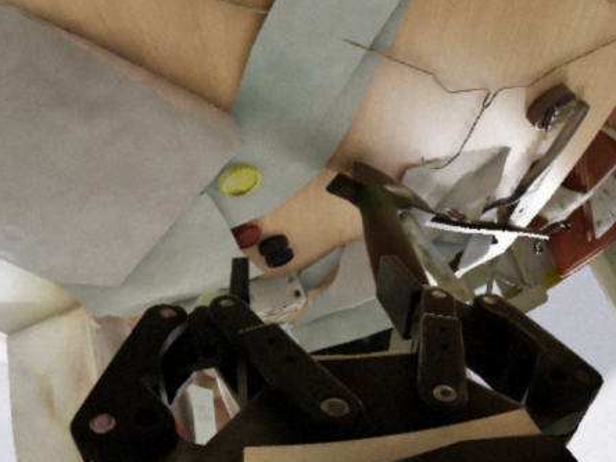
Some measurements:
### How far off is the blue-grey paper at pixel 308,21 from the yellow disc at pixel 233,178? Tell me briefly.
Approximately 5.0 inches.

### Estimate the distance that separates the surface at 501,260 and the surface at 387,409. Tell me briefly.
About 67.1 inches.

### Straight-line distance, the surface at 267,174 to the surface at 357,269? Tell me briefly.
Best guess: 8.5 inches.

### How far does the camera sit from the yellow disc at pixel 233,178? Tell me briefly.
It's 10.7 inches away.

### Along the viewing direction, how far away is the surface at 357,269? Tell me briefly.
18.1 inches or so.

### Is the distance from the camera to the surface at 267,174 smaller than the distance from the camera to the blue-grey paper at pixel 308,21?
no

